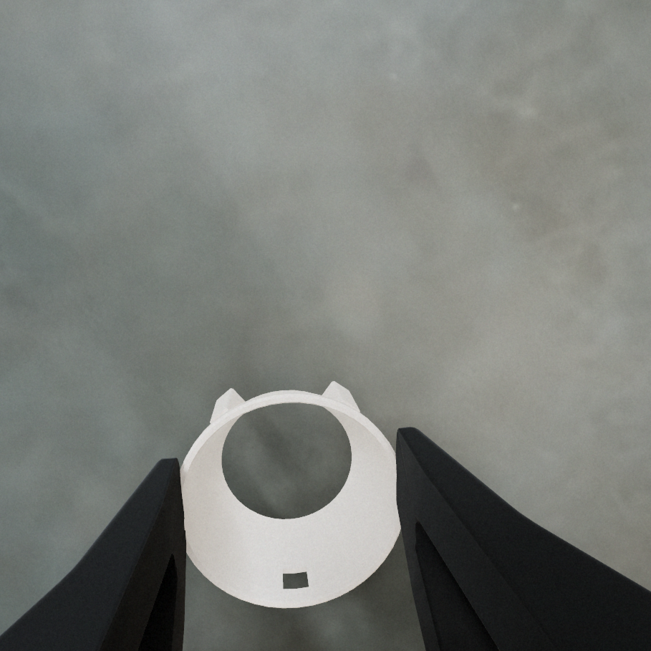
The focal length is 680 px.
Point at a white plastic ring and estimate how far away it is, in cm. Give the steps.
Location: (257, 545)
Endpoints: (183, 503), (395, 488)
Size in the image = √((395 − 183)² + (503 − 488)²) = 213 px
Real size ≈ 3.6 cm
Depth = focal length × real size ÷ size in the image = 680 × 3.6 ÷ 213 = 11.5 cm
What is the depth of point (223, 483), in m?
0.129
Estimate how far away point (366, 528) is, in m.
0.122
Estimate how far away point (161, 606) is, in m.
0.098
